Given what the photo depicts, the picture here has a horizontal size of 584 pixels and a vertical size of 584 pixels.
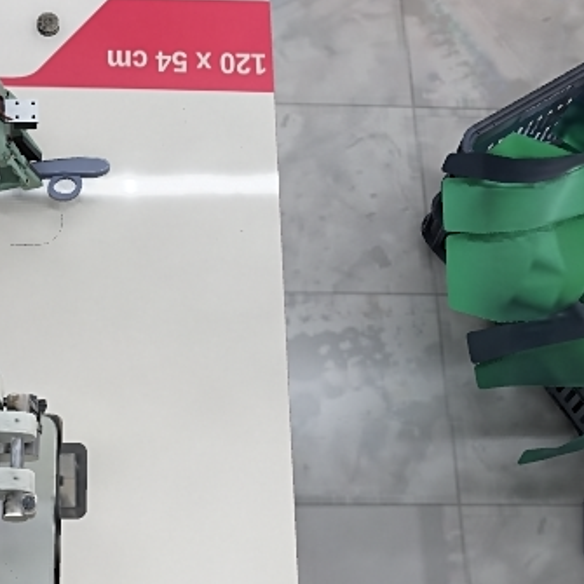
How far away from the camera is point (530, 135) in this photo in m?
2.495

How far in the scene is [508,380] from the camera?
2147mm

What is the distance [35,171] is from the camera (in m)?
1.598

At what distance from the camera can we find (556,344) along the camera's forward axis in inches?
85.93

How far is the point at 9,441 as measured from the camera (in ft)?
4.360

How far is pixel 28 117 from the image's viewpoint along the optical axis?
1502 mm

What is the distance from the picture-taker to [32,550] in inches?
58.31

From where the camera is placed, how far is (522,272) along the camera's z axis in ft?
7.310

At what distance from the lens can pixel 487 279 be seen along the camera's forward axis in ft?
7.275
